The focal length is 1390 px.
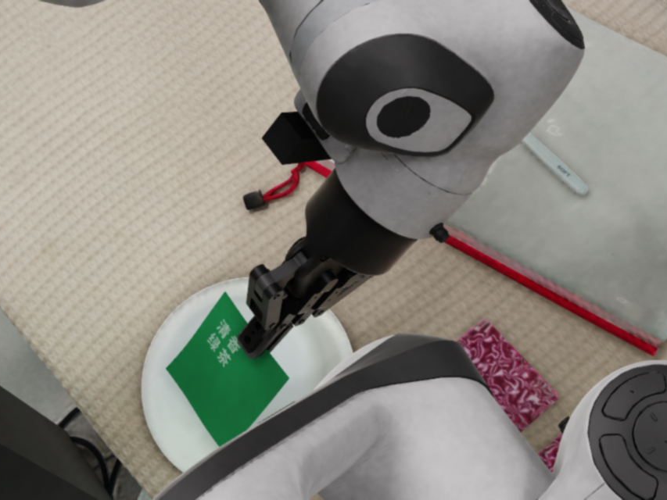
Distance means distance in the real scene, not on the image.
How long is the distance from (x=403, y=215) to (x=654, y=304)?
284 millimetres

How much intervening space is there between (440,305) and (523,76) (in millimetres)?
312

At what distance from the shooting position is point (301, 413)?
0.583 m

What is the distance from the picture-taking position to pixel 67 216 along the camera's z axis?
46.11 inches

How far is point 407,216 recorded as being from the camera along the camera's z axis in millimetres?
906

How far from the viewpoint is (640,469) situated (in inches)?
23.38

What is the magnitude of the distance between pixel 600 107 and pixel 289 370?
0.335m

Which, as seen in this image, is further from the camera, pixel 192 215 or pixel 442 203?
pixel 192 215

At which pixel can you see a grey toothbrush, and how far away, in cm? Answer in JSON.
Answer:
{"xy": [579, 186], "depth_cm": 112.1}

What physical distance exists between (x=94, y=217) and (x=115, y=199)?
0.076ft

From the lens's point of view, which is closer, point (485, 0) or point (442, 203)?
point (485, 0)

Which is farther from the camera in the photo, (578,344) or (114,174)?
(114,174)

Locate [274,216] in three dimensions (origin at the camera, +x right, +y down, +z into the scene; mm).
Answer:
(-49, -28, 1152)

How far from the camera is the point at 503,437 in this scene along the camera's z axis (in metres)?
0.654

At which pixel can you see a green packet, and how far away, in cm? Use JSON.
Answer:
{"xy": [216, 369], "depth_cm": 106.0}

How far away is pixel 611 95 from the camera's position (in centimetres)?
115.0

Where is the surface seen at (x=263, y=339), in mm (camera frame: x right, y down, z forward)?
(-52, 66, 1018)

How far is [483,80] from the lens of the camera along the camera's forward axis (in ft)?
2.720

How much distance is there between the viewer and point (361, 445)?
61.4 cm
